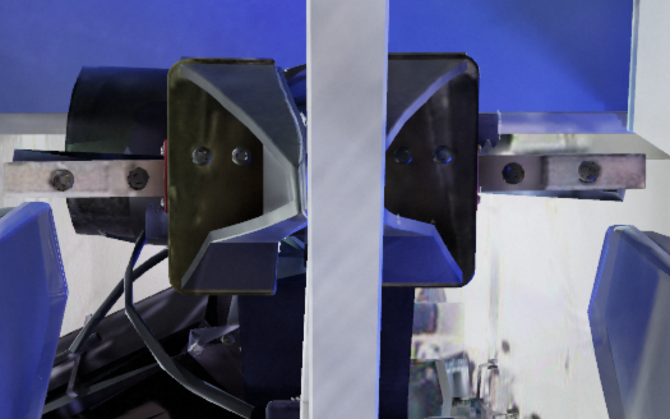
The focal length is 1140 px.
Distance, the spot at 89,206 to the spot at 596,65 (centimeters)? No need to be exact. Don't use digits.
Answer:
Forty-one centimetres.
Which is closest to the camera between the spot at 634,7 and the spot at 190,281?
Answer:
The spot at 190,281.
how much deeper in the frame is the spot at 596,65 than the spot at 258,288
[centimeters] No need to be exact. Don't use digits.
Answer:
Forty-one centimetres.
